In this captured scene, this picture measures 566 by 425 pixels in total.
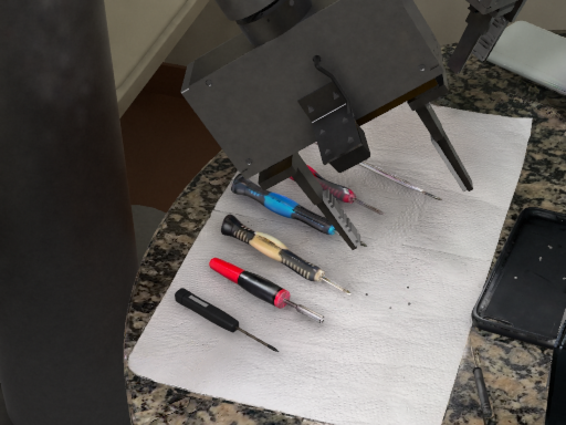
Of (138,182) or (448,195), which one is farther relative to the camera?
(138,182)

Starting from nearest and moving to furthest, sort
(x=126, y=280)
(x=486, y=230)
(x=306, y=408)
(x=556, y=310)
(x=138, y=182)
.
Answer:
(x=306, y=408) < (x=556, y=310) < (x=486, y=230) < (x=126, y=280) < (x=138, y=182)

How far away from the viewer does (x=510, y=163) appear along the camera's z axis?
1082 millimetres

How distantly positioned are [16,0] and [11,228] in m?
0.23

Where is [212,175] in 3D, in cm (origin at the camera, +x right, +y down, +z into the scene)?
(-5.8, -3.1, 108.6)

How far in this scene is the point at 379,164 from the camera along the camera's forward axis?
1.09m

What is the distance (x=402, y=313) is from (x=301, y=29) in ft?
0.84

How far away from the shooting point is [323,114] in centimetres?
81.1

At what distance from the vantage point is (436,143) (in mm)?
838

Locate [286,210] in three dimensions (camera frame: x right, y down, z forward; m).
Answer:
(0.003, -0.001, 1.027)

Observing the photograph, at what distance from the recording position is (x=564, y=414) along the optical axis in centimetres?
84.4

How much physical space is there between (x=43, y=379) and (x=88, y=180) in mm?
236

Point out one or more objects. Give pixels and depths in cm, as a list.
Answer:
- black screwdriver (202, 309): 94.2 cm
- small grey screwdriver (482, 397): 87.3 cm

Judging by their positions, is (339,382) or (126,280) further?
(126,280)

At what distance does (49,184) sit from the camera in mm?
1134

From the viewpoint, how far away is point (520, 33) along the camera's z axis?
4.035ft

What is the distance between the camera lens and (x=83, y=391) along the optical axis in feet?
4.24

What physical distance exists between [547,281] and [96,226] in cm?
42.9
